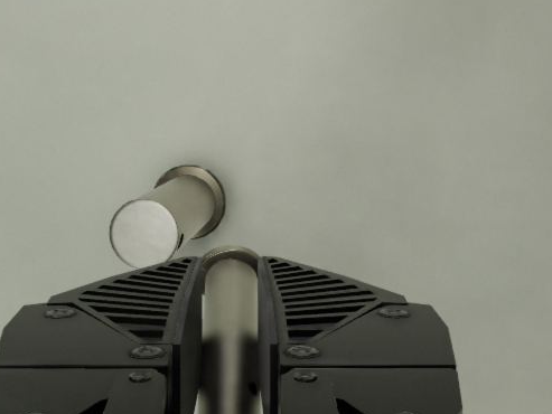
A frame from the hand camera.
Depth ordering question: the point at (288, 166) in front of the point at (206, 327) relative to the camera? no
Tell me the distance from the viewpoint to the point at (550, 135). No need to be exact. About 10 inches from the camera.
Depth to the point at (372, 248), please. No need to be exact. Approximately 11 inches.
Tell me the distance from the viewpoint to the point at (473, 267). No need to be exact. Roughly 11 inches from the viewpoint.
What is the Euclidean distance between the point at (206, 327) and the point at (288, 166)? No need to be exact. I'd say 4 inches.
